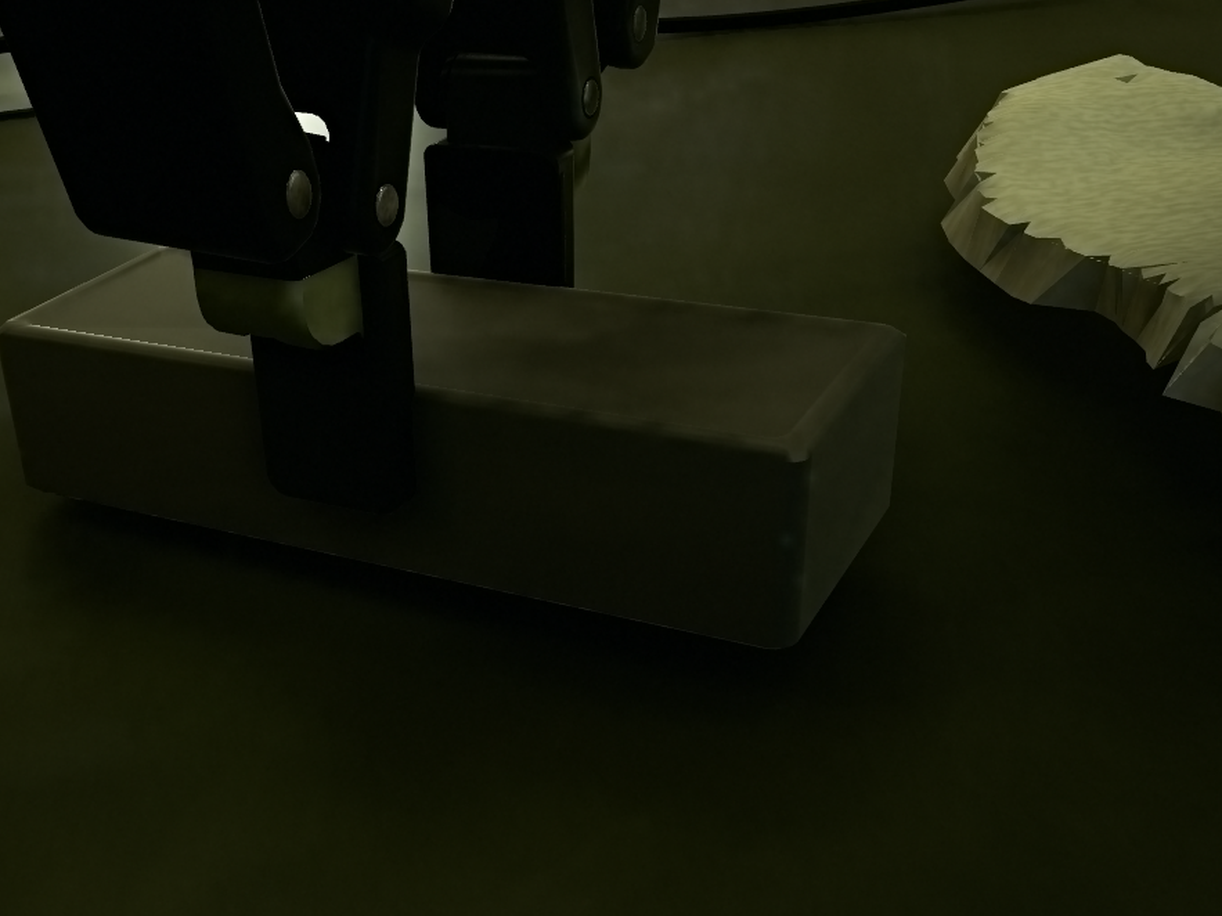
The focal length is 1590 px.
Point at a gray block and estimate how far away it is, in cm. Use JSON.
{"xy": [760, 429], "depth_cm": 19.3}
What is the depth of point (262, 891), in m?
0.18
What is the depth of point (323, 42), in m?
0.18
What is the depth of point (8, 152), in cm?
43.9
